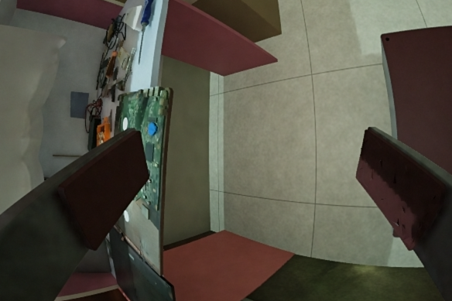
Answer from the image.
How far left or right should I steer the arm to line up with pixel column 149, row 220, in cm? Left: 18.0 cm.
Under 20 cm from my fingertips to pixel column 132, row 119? Nope.
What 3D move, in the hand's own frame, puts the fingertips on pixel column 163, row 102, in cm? Left: 13.6 cm / down: 2.6 cm / forward: 24.2 cm.
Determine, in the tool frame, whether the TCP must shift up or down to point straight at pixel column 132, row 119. Down.
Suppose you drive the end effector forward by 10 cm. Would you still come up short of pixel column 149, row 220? Yep.
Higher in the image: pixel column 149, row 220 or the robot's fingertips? The robot's fingertips.
